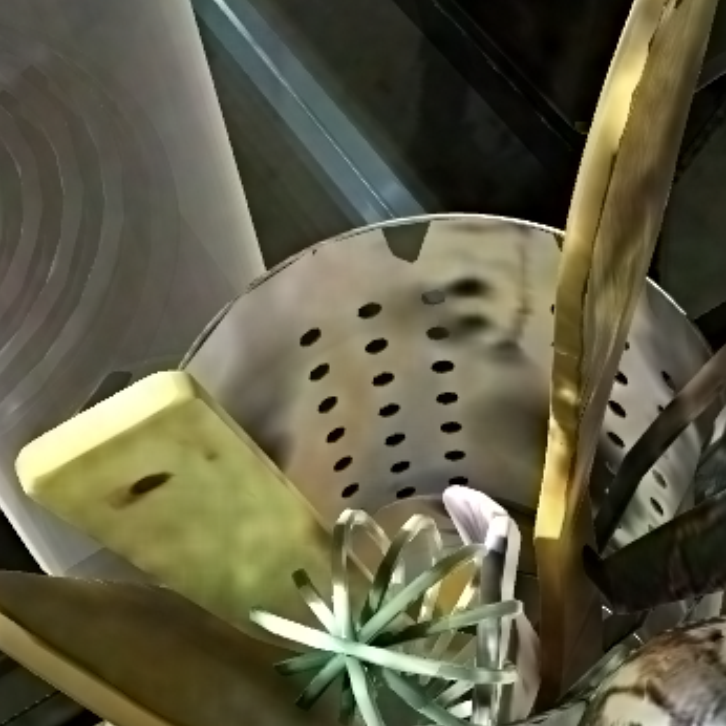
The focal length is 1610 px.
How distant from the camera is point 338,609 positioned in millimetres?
246

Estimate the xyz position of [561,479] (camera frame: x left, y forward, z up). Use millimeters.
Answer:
(-38, 304, -22)

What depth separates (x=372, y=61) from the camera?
515 mm

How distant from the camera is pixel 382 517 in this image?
1.422ft

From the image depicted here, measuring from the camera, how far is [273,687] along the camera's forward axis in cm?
25.5

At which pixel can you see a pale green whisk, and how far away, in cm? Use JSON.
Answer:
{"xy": [395, 689], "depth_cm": 24.9}

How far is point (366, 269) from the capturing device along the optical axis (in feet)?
1.183

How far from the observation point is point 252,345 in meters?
0.358

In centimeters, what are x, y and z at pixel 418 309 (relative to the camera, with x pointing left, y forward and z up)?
(-1.3, 37.8, 1.2)

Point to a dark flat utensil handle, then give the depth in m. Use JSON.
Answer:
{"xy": [722, 527], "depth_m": 0.274}

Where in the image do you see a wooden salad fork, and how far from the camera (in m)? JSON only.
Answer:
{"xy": [571, 609], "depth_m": 0.333}

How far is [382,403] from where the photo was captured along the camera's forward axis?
408 mm

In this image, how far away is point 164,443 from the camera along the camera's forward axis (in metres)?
0.207

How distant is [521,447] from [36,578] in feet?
0.704
